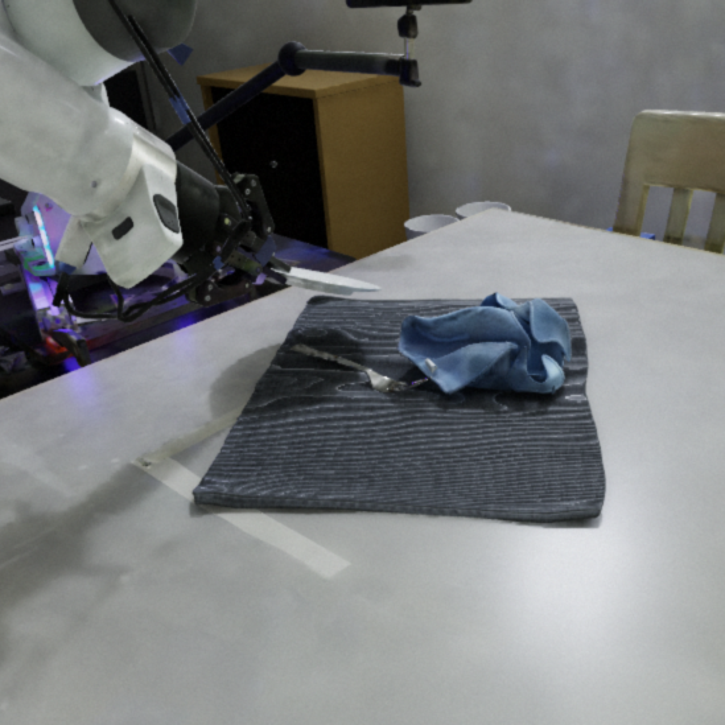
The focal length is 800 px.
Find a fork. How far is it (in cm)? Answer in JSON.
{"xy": [390, 388], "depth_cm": 78.5}
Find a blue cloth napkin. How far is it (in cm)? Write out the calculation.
Position in the image: (472, 350)
Edges: (399, 344), (570, 342)
Span in pixels = sqrt((570 - 399)^2 + (344 - 342)^2) = 171 px
Physical span ≈ 16.8 cm
Depth = focal length * physical span / span in pixels = 800 * 16.8 / 171 = 78.6 cm
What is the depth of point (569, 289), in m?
0.98
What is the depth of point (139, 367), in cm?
88.1
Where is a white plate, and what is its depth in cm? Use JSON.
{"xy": [353, 284], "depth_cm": 89.3}
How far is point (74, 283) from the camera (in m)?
1.03
